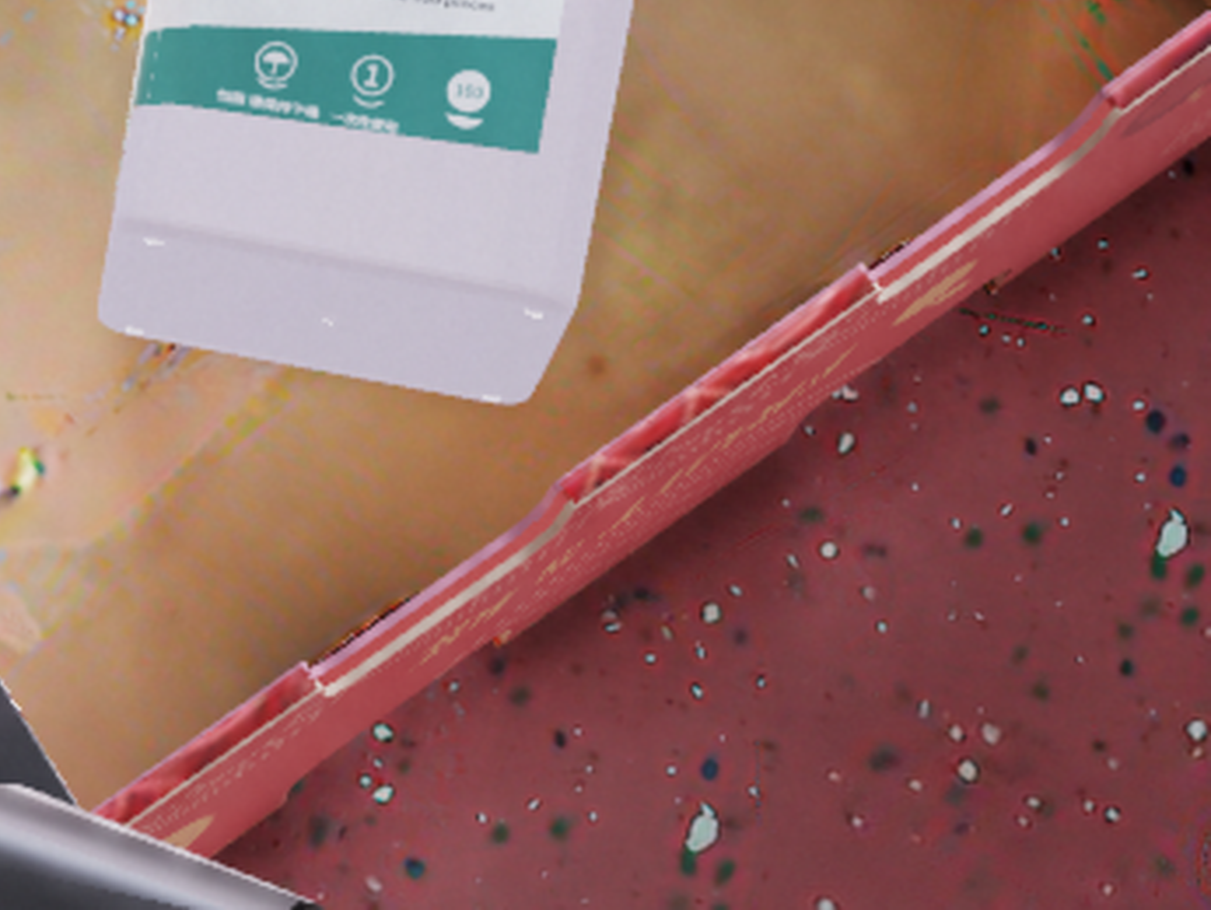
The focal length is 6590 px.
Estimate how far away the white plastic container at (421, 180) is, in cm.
92.6
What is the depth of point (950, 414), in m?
0.999
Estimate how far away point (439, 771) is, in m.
0.979
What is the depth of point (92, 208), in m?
0.998
